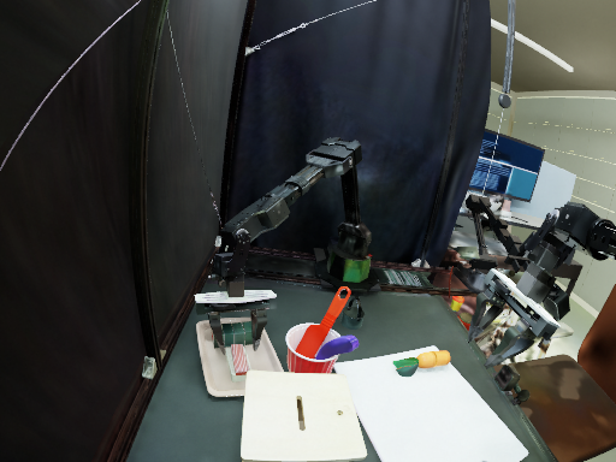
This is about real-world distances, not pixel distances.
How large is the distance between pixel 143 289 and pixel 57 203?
215mm

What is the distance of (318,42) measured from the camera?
82.1 centimetres

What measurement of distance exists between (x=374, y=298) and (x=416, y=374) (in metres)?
0.321

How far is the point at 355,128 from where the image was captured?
95.8 cm

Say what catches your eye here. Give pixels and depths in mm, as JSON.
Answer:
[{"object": "hollow cylinder", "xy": [347, 320], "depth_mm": 700}, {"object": "red utensil", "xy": [313, 341], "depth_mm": 509}, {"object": "orange toy carrot", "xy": [407, 368], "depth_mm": 553}, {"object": "toy salmon slice", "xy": [238, 361], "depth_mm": 500}]

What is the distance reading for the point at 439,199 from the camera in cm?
100.0

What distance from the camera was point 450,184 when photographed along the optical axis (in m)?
1.031

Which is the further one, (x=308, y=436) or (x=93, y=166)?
(x=308, y=436)

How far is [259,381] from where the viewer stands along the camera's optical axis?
1.235 feet

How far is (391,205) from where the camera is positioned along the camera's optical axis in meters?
1.029

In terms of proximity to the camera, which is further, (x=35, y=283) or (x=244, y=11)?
(x=244, y=11)

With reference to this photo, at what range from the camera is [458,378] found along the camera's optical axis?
1.792ft

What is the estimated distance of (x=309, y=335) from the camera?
517mm

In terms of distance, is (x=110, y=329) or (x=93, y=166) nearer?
(x=93, y=166)

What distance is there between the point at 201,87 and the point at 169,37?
0.216 meters

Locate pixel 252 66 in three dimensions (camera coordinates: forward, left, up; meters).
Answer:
(0.840, 0.178, 0.522)

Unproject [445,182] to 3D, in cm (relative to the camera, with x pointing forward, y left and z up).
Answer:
(101.4, -50.8, 18.0)

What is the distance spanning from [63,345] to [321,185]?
0.905 metres
